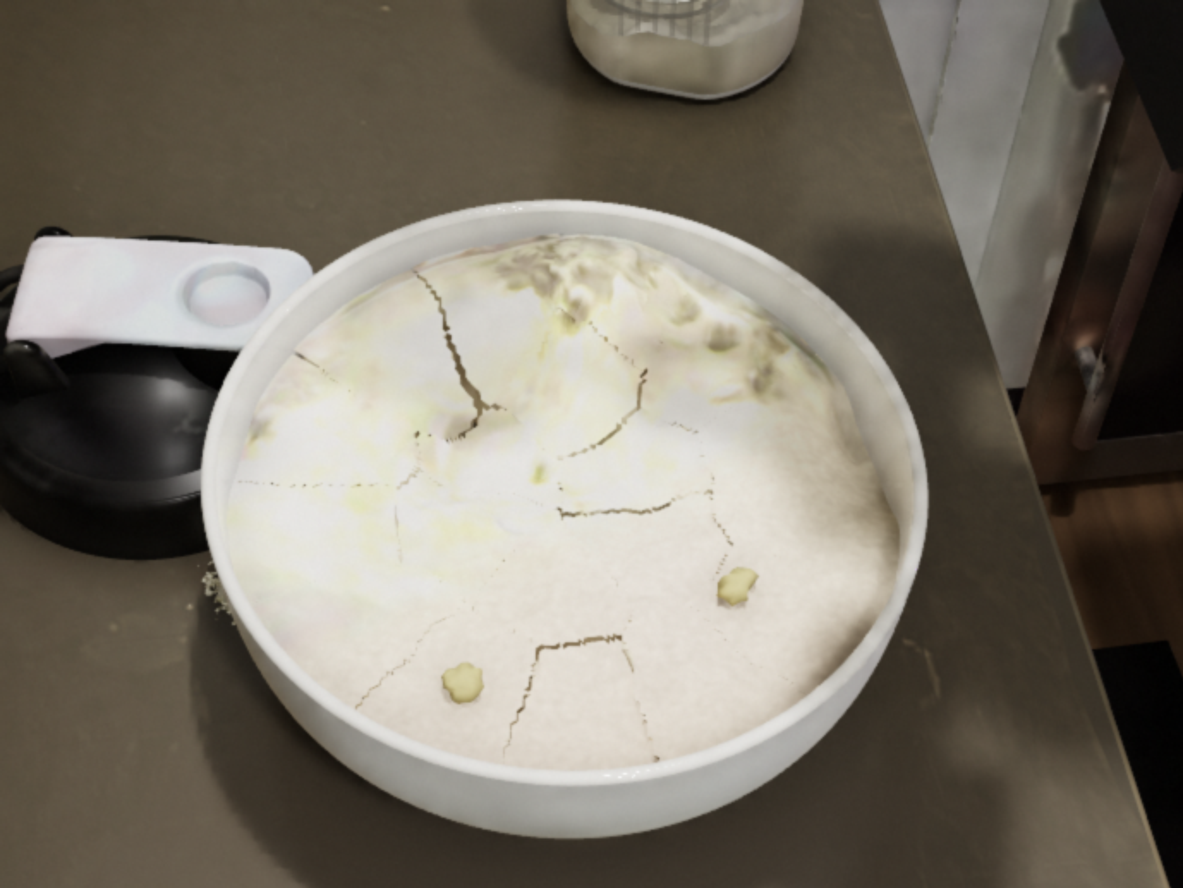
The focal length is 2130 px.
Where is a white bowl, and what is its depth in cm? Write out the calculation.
Position in the image: (515, 796)
Opposite edges: (202, 518), (926, 518)
Span in pixels = 926 - 202 = 724 px
Real span ≈ 16.5 cm
Depth = focal length × real span / span in pixels = 2130 × 16.5 / 724 = 48.5 cm
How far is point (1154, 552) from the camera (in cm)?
172.6
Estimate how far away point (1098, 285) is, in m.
1.53
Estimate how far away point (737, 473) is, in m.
0.50
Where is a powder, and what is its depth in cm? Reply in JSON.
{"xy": [306, 524], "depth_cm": 48.4}
